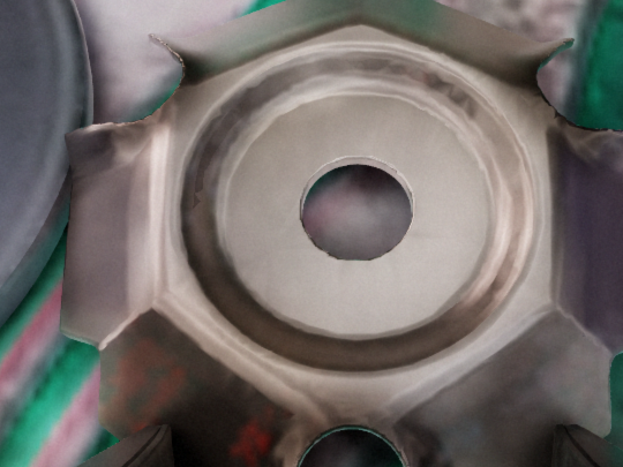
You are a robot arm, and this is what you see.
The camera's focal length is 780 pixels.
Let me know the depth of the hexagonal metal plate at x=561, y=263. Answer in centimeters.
Estimated at 9.8 cm.
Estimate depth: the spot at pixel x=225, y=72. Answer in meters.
Roughly 0.111 m.
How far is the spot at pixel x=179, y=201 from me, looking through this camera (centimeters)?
Approximately 10.4 cm.
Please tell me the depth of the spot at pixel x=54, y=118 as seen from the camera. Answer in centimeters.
Estimated at 12.2 cm.
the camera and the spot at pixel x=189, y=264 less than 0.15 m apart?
Yes
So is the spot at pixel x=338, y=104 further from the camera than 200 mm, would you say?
No
